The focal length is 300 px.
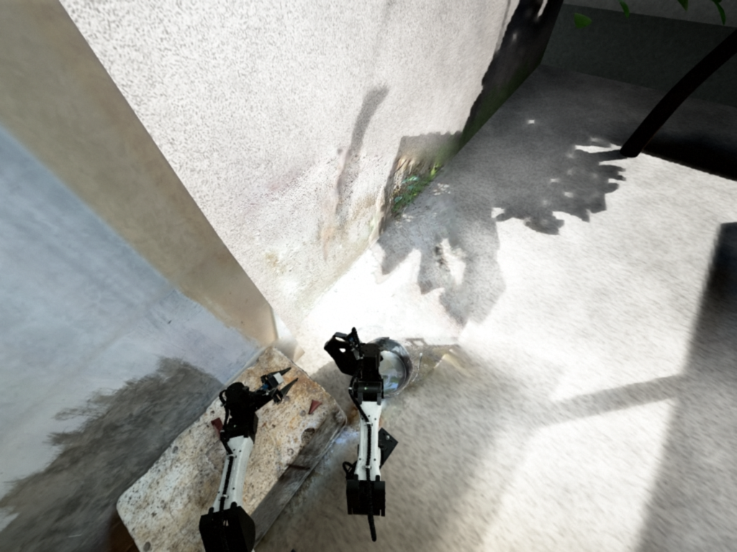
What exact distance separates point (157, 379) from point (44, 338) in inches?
14.62

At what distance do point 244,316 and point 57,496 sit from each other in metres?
0.726

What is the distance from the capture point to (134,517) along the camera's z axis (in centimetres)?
102.4

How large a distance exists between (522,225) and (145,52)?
7.534ft

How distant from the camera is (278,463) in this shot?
1.094 metres

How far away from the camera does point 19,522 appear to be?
2.732ft

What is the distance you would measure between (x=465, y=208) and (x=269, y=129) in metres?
1.742

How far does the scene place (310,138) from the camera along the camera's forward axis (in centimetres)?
120.8

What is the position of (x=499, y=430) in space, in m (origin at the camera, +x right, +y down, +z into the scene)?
(0.646, 0.767, 1.465)

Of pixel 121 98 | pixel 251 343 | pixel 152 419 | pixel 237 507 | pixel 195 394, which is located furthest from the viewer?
pixel 251 343

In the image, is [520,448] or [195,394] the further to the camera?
[520,448]

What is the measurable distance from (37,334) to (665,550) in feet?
7.346

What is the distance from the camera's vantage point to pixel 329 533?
4.172ft

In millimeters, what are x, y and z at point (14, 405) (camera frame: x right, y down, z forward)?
(-829, 302, 693)

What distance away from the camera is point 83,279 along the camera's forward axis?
690 mm

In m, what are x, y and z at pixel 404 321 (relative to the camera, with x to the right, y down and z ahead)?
(0.224, 0.282, 1.827)

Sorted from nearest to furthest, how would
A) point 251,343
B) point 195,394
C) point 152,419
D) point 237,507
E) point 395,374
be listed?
point 237,507
point 152,419
point 195,394
point 251,343
point 395,374

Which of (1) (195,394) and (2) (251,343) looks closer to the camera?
(1) (195,394)

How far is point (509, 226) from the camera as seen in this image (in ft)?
7.354

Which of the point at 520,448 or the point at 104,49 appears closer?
the point at 104,49

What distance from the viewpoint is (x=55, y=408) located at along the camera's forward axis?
30.38 inches

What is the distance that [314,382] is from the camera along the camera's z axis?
1.260 m

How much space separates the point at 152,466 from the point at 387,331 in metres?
1.211
